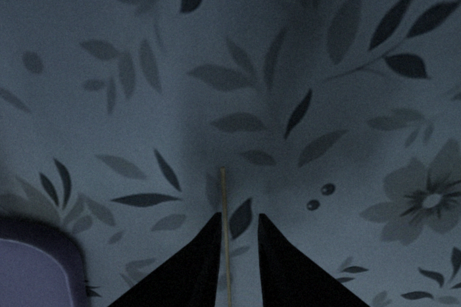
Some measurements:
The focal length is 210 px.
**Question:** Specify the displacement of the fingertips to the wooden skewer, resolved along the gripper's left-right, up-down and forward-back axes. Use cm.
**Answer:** 1.0cm to the left, 0.9cm up and 2.0cm forward.

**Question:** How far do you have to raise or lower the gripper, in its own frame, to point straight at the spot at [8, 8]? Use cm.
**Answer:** 10.0cm up.

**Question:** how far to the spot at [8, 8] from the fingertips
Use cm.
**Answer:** 14.5cm.

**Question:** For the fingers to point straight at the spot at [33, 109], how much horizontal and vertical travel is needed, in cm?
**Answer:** 11.0cm to the left and 5.5cm up.

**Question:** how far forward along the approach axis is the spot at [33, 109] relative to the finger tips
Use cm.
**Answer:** 2.1cm.

